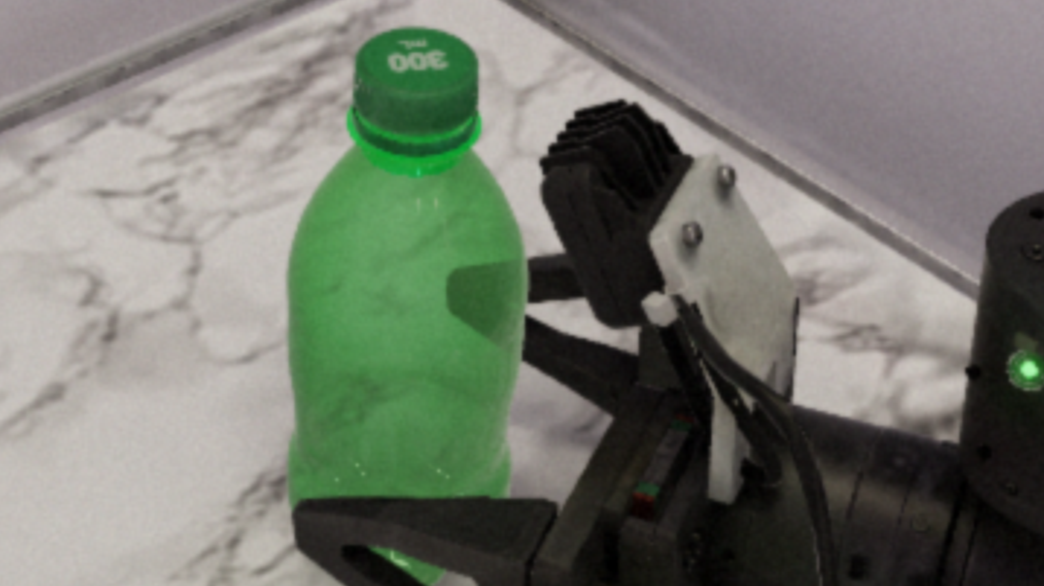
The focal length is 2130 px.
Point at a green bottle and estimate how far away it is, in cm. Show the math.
Position in the image: (363, 284)
Edge pixels: (288, 307), (527, 307)
Span in the image = 527 - 288 = 239 px
Real span: about 6.0 cm
Distance = focal length * real span / span in the image = 2130 * 6.0 / 239 = 53.5 cm
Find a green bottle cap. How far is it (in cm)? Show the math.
Position in the image: (430, 97)
Edge pixels: (352, 81), (478, 81)
Span in the image = 478 - 352 = 126 px
Real span: about 3.0 cm
Distance = focal length * real span / span in the image = 2130 * 3.0 / 126 = 50.7 cm
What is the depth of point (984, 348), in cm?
46.7
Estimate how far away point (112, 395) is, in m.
0.650
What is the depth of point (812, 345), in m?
0.671
